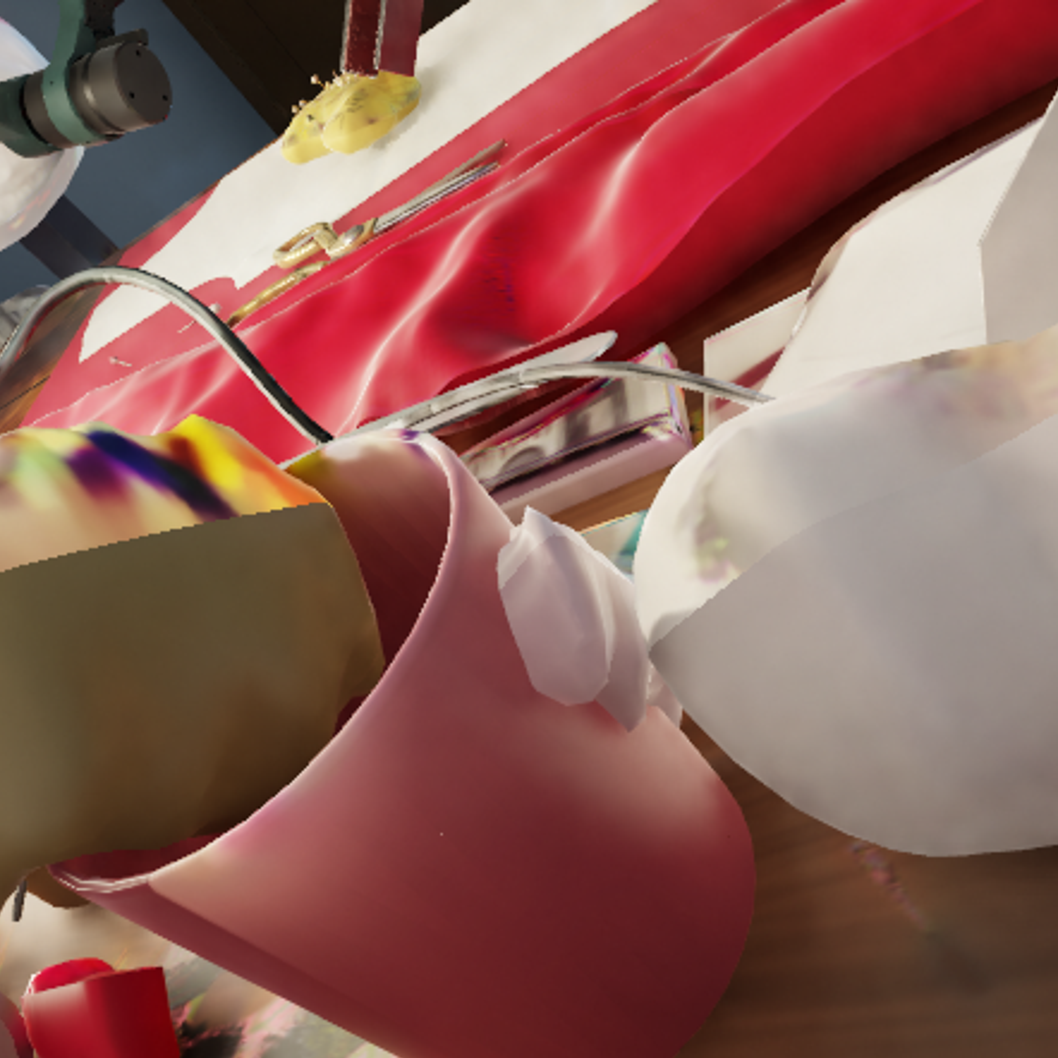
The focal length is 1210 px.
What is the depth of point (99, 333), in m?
0.876
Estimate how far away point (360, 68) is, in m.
0.595
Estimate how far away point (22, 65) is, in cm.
106.5
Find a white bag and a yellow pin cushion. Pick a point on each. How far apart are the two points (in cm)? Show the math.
White bag: at (865, 563), depth: about 18.3 cm
Yellow pin cushion: at (372, 118), depth: about 73.4 cm
Difference across the image: about 32.0 cm
Depth difference = 73.4 - 18.3 = 55.1 cm
Total distance = sqrt(difference across the image^2 + depth difference^2) = sqrt(32.0^2 + 55.1^2) = 63.7 cm
